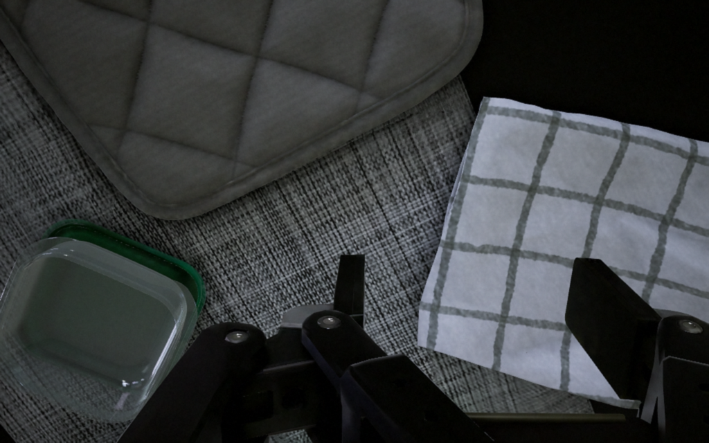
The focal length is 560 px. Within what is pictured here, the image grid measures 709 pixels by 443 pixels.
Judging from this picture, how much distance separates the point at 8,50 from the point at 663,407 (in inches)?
11.73

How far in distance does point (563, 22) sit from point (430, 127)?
8.4 cm

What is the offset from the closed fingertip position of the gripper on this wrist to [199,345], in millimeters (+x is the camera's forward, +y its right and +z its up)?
(-60, -63, -6)

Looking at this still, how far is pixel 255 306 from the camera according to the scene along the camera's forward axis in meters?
0.323

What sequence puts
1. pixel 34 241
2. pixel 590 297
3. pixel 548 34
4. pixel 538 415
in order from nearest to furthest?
pixel 538 415 → pixel 590 297 → pixel 548 34 → pixel 34 241

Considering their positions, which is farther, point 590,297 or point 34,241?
point 34,241

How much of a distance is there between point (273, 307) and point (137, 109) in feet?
0.427

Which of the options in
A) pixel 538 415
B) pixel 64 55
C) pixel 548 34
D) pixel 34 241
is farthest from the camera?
pixel 34 241

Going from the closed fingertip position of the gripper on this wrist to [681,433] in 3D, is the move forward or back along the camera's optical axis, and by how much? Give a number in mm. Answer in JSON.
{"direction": "back", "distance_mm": 88}

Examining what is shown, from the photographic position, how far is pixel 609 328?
13.8 centimetres

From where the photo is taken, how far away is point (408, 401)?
8.7 centimetres

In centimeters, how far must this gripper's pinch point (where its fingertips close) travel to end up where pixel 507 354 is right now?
15.3

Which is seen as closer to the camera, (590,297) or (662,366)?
(662,366)

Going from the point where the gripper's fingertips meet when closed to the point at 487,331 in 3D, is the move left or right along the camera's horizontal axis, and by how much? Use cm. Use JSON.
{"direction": "right", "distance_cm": 3.9}

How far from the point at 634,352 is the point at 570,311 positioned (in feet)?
0.114

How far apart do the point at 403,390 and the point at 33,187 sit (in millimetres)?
276

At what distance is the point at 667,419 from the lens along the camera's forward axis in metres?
0.084

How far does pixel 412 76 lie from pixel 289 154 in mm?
73

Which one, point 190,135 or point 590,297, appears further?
point 190,135

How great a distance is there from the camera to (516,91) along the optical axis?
0.961ft

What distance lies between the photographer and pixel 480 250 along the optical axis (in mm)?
298

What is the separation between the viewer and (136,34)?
266 millimetres

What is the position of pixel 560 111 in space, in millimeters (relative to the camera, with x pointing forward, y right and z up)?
(291, 107, 57)

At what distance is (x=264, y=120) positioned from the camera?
278 mm

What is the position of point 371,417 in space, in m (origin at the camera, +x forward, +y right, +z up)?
(0.090, 0.003, -0.031)

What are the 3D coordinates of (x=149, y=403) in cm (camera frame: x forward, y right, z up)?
(9.2, -3.4, -3.0)

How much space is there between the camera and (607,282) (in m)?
0.144
